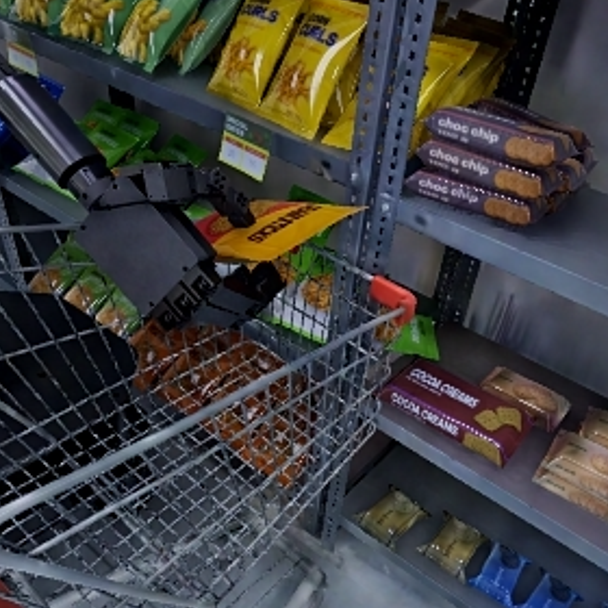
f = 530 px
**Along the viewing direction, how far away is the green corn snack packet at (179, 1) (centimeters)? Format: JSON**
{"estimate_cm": 102.7}

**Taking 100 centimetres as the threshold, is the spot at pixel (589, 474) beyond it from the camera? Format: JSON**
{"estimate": false}

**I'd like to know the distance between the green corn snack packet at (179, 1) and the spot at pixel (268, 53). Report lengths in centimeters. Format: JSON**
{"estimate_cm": 20.9}

